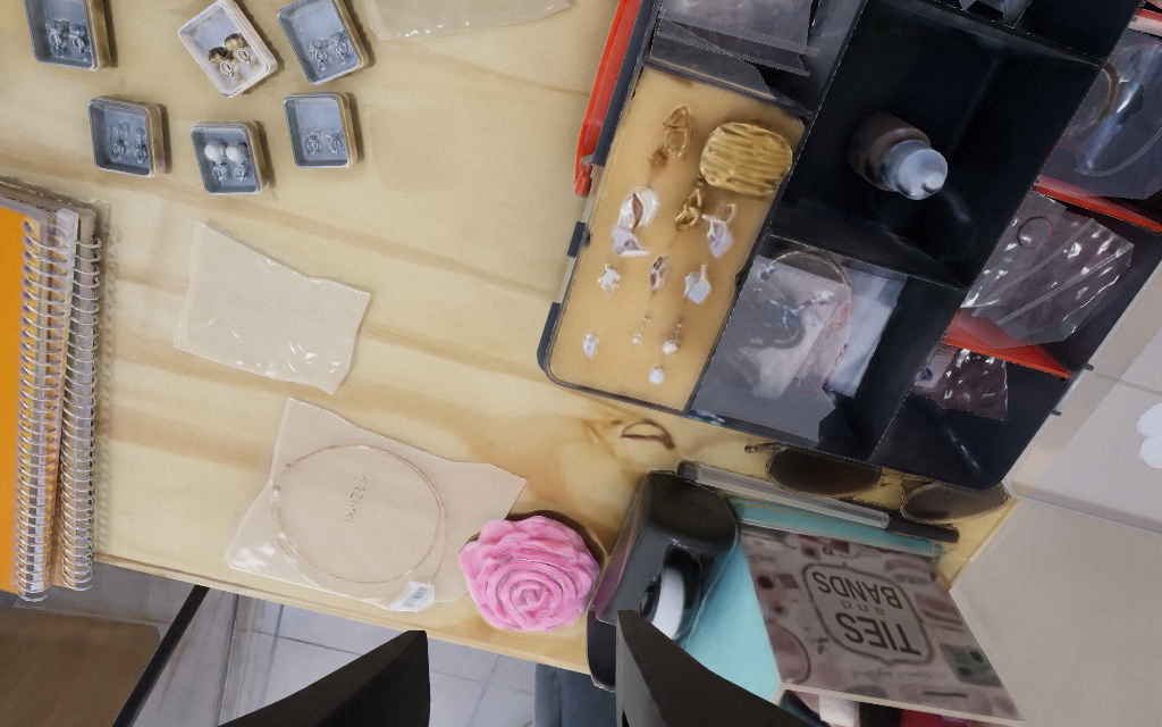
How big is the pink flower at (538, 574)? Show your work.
Actual span: about 6.4 cm
Edges: (464, 574), (598, 574)
Span in the image = 598 - 464 = 134 px
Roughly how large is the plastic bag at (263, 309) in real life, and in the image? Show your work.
Actual span: about 6.6 cm
Edges: (189, 285), (355, 340)
Span in the image = sqrt((355 - 189)^2 + (340 - 285)^2) = 175 px
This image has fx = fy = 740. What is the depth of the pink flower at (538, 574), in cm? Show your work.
Distance = focal length * actual span / span in the image = 740 * 6.4 / 134 = 35.3 cm
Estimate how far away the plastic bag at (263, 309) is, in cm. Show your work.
Distance = focal length * actual span / span in the image = 740 * 6.6 / 175 = 27.9 cm
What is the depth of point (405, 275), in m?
0.292
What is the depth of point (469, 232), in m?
0.284
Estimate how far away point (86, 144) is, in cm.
26.8
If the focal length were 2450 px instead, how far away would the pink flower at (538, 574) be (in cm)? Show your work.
Distance = focal length * actual span / span in the image = 2450 * 6.4 / 134 = 117.0 cm
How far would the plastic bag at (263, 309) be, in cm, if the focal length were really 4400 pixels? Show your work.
Distance = focal length * actual span / span in the image = 4400 * 6.6 / 175 = 165.9 cm
